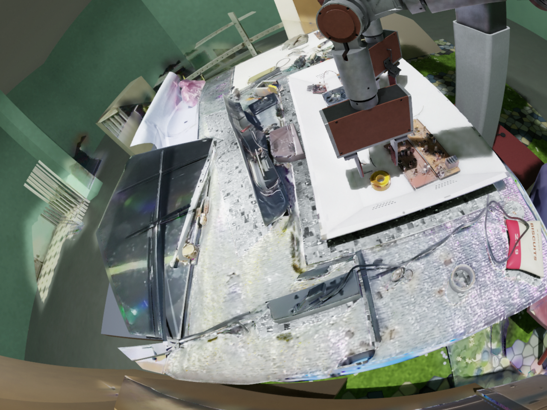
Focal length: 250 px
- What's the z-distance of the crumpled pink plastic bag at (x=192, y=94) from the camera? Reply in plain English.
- The range from the camera to the crumpled pink plastic bag at (x=192, y=94) is 1274 millimeters.
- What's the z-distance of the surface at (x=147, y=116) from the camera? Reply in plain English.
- The range from the camera to the surface at (x=147, y=116) is 1091 millimeters.
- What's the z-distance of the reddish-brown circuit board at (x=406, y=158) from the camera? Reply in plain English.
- The range from the camera to the reddish-brown circuit board at (x=406, y=158) is 510 millimeters.
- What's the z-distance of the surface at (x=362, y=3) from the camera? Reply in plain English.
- The range from the camera to the surface at (x=362, y=3) is 233 millimeters.
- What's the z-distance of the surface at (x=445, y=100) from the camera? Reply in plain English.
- The range from the camera to the surface at (x=445, y=100) is 493 millimeters.
